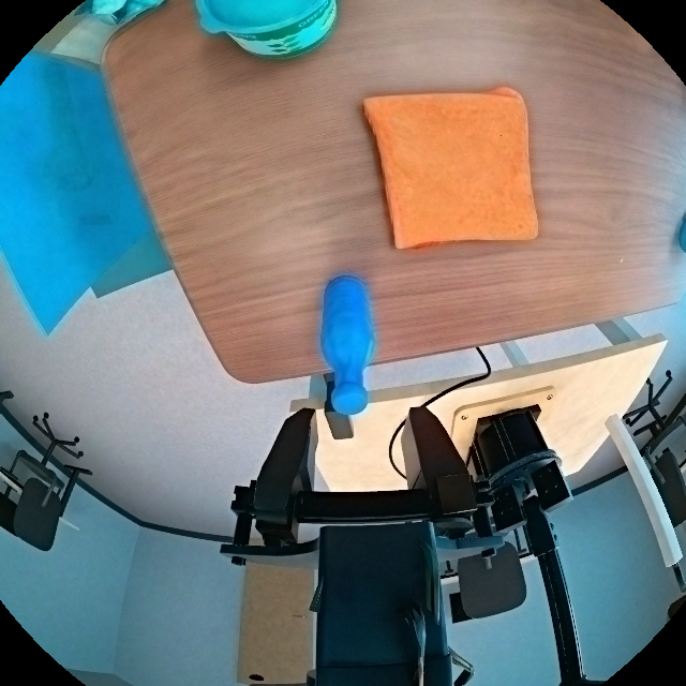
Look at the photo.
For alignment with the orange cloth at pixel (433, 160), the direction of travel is right.
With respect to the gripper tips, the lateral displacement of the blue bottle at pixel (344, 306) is 0.7 cm to the left.
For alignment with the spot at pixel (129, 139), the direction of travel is left.
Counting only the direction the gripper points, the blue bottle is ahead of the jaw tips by 7.1 cm.
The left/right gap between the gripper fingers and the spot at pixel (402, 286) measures 3.7 cm to the right.
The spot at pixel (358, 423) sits 20.7 cm from the gripper's fingertips.
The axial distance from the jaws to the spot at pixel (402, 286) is 11.6 cm.
